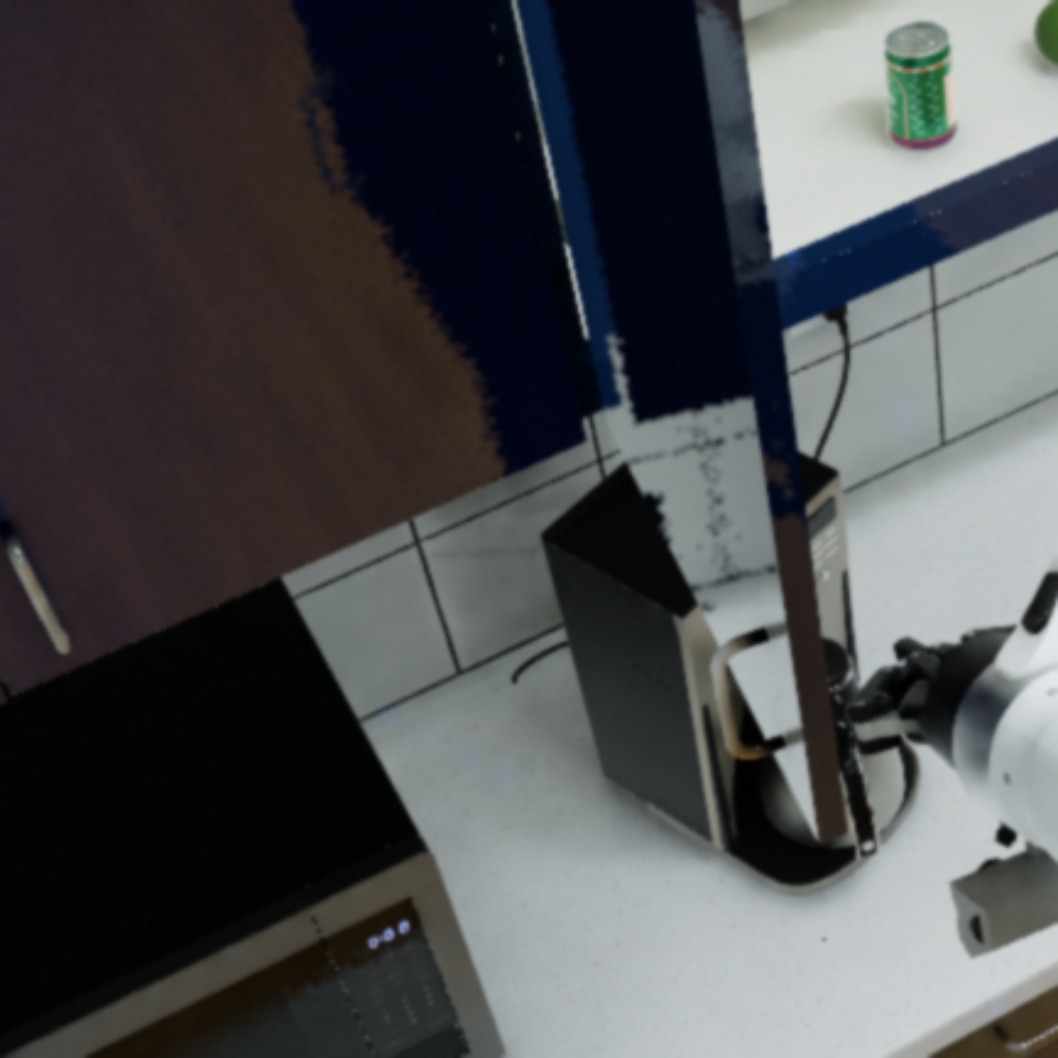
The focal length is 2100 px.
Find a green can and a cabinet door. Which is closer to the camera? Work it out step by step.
Green can: at (912, 50), depth ≈ 165.1 cm
Cabinet door: at (669, 341), depth ≈ 123.8 cm
Comparison: 123.8 < 165.1
Answer: cabinet door
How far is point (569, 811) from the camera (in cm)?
209.0
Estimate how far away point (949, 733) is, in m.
1.009
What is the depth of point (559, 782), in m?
2.118
